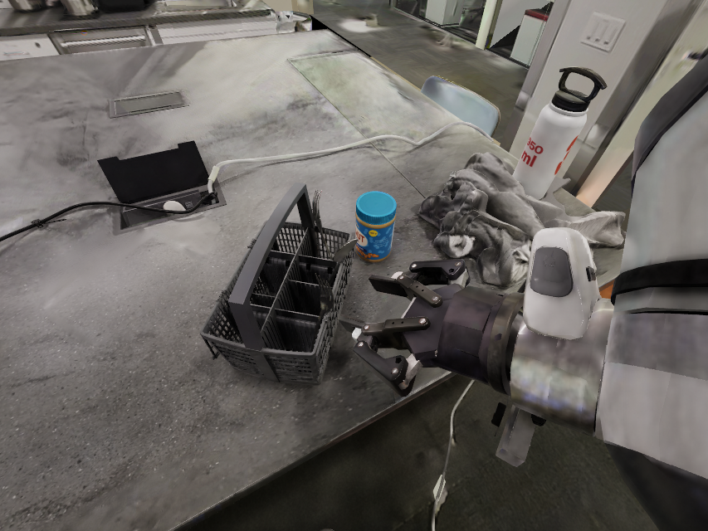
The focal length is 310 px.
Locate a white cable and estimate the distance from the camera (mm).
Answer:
(215, 168), 787 mm

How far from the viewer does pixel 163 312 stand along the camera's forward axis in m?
0.56

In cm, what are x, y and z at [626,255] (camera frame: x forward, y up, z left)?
(12.2, 0.4, -11.3)

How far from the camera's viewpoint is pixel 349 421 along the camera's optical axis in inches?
17.45

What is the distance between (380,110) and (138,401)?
3.382ft

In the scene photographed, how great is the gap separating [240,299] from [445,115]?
1.01 meters

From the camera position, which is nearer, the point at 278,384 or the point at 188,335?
the point at 278,384

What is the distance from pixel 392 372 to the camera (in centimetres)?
24.7

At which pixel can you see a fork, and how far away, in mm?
(326, 302), 411 mm

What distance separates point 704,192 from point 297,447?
46.5 centimetres

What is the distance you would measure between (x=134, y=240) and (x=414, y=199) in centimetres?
61.7

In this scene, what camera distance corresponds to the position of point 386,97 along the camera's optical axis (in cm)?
114.5

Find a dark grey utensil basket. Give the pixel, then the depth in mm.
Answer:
(295, 283), 465 mm

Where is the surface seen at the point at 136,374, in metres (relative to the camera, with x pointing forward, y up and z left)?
(0.493, -0.164, 0.324)

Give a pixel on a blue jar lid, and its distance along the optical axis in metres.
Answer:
(372, 207), 0.552 metres

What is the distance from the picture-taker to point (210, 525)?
3.693 ft

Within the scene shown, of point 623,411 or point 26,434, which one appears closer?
point 623,411

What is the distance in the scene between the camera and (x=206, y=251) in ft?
2.14

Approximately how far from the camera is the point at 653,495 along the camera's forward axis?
0.09 m

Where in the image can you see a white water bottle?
[551,144]

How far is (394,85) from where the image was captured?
4.003 feet

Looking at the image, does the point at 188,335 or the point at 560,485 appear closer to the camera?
the point at 188,335

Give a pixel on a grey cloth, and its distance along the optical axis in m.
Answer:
(469, 226), 0.592 m
